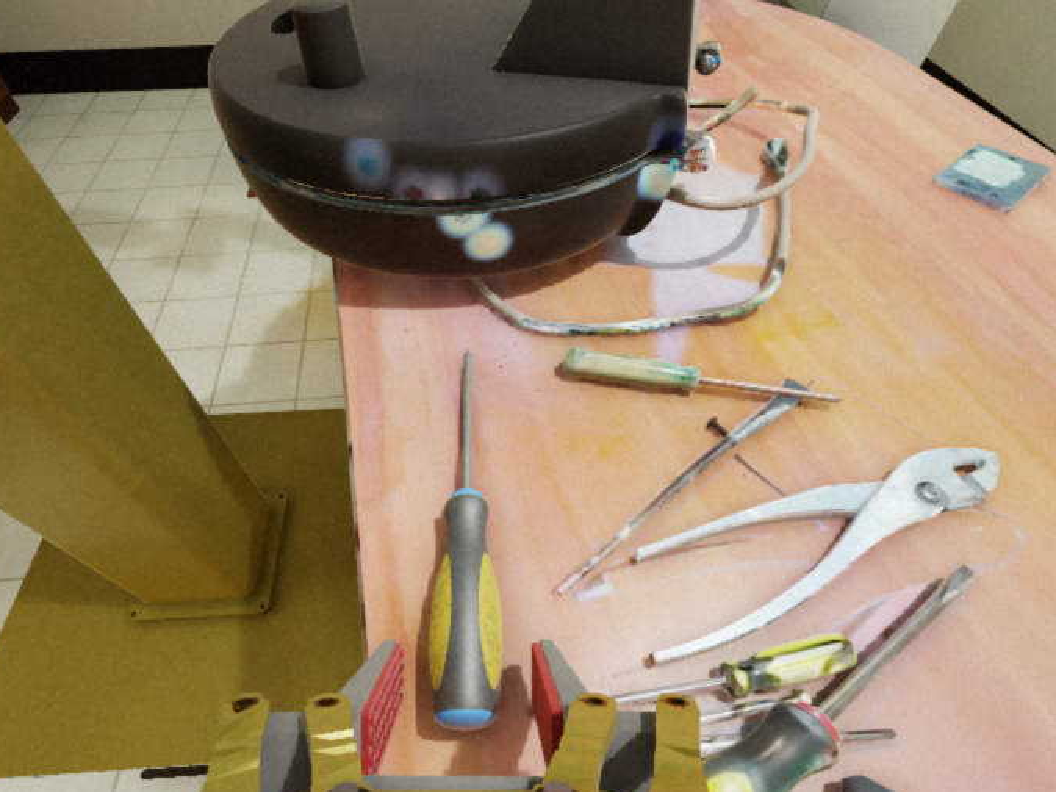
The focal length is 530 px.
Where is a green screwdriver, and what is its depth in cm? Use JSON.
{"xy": [676, 374], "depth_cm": 28.3}
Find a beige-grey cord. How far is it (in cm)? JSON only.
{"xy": [779, 152], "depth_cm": 41.5}
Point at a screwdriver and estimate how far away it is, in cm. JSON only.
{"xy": [477, 620], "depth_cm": 19.5}
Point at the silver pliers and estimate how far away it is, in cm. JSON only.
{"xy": [915, 482], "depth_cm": 24.7}
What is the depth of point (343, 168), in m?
0.26
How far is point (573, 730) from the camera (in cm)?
11.4
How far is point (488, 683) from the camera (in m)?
0.19
